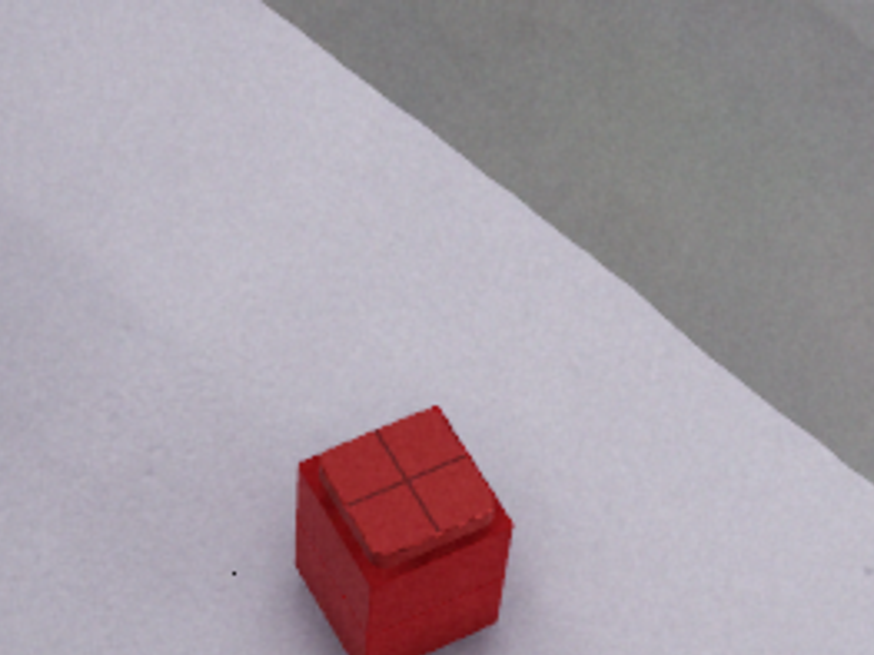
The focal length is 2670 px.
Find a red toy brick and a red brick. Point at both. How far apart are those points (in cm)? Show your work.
Red toy brick: at (417, 483), depth ≈ 51.0 cm
Red brick: at (453, 613), depth ≈ 53.1 cm
Gap in the image plane ≈ 2.6 cm
Depth gap = 53.1 - 51.0 = 2.1 cm
Total distance = √(gap in the image plane² + depth gap²) = √(2.6² + 2.1²) = 3.3 cm
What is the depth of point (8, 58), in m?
0.607
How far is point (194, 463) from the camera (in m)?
0.558
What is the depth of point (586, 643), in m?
0.546
